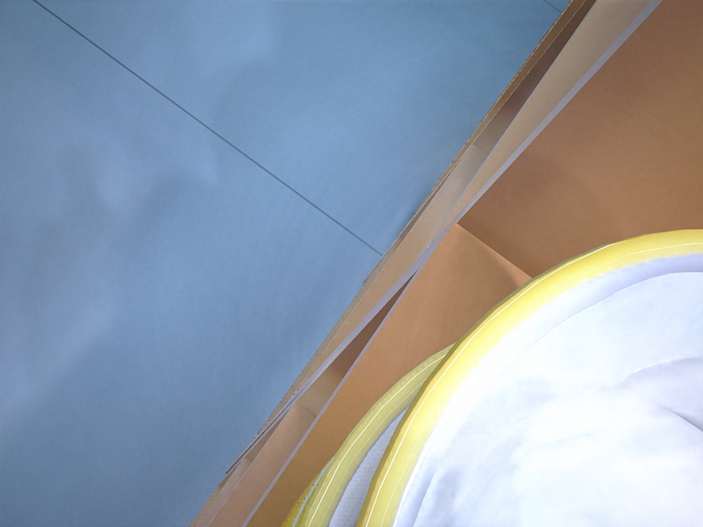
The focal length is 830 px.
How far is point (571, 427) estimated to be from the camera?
150 millimetres

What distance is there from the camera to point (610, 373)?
12.8 centimetres

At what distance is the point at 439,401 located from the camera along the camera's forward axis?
102 mm

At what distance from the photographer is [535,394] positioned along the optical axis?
0.12 metres

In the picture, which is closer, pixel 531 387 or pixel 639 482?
pixel 531 387

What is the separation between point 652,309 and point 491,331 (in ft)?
0.10

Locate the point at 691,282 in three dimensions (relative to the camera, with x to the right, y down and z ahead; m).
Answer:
(0.048, 0.003, 0.118)

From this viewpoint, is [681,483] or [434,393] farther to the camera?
[681,483]

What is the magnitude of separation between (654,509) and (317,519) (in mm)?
68

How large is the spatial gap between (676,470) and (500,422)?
0.164ft

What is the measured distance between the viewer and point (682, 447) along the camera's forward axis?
0.506ft

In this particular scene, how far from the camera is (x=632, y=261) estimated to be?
0.11 metres

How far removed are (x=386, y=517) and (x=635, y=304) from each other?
48 millimetres

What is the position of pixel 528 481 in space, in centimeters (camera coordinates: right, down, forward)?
(3.2, 4.0, 15.1)

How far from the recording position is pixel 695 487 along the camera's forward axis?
15.6 cm

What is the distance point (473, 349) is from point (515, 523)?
0.06 m

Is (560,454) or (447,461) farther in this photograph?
(560,454)

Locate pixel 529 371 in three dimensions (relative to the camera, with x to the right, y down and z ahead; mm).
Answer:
(25, 15, 116)

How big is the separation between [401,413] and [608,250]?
0.04 m

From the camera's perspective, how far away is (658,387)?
0.15m

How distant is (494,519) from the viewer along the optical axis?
0.482 ft
